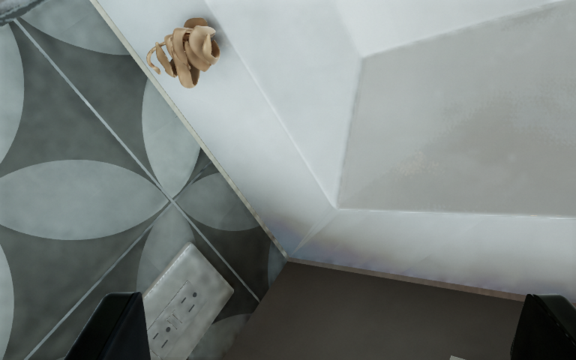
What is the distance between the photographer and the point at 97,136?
0.352 m

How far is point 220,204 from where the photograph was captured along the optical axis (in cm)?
43.9

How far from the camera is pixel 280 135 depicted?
1.132 ft

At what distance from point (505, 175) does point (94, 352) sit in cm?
28.0

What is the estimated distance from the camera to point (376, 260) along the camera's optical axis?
0.403 meters

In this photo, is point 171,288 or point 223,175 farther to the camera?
point 223,175

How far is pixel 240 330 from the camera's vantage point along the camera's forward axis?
455mm

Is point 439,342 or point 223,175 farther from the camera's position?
point 223,175

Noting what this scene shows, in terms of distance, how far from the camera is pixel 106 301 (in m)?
0.084

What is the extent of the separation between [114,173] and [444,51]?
0.296 meters

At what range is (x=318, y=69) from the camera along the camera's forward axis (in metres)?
0.359

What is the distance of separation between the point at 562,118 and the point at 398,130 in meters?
0.118

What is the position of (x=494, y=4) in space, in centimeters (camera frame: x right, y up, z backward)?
(15.3, 12.9, -30.7)

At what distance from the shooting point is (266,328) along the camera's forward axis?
1.443 feet

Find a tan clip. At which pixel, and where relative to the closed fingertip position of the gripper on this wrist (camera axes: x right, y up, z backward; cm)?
[187, 45], offset (-7.8, 11.8, -17.6)

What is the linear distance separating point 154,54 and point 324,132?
163 mm

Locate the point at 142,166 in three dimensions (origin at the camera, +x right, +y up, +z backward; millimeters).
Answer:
(-133, 12, -379)

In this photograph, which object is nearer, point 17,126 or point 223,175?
point 17,126
